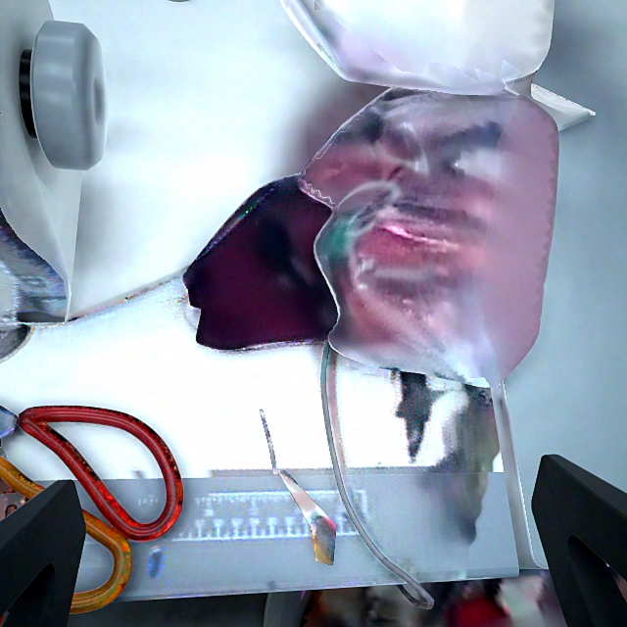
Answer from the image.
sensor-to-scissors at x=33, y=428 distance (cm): 32
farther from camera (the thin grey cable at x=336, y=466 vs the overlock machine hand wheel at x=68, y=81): thin grey cable
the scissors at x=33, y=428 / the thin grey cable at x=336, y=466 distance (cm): 17
